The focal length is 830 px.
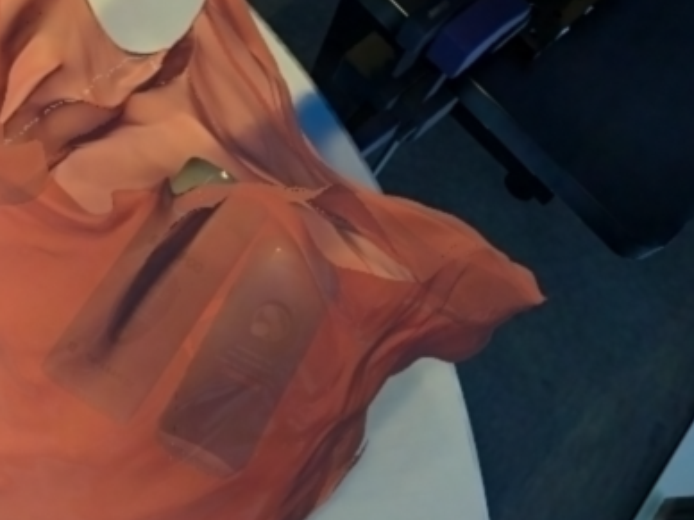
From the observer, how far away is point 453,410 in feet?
1.34

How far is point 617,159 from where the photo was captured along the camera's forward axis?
1.882 feet

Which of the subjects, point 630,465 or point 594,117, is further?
point 630,465

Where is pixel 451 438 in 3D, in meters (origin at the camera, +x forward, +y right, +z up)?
(0.405, 0.049, -0.085)

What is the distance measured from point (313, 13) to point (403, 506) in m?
1.50

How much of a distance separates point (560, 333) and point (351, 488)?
4.378 feet

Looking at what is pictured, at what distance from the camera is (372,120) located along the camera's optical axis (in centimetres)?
58.7

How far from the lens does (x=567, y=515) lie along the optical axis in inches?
60.82

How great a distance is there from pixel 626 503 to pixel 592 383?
219 millimetres

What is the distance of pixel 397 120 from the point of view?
0.59 meters

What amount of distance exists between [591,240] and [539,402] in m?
0.36

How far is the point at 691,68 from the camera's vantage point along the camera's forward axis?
61.3cm

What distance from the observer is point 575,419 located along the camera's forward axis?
1.61m

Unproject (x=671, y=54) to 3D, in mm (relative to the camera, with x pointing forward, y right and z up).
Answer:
(613, 230, 147)

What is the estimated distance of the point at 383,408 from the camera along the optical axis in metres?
0.40

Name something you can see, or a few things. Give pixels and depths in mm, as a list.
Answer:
- plastic bag (77, 213): 239 mm
